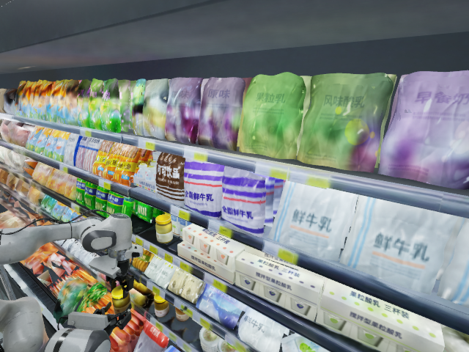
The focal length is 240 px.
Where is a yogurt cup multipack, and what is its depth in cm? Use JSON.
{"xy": [245, 264], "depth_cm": 76.9}
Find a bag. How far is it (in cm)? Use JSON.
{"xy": [335, 106], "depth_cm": 54.0}
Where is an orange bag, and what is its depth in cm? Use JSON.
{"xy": [130, 153], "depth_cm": 105.5}
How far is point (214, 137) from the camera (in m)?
0.741
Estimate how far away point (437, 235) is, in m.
0.464
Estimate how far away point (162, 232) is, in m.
1.016
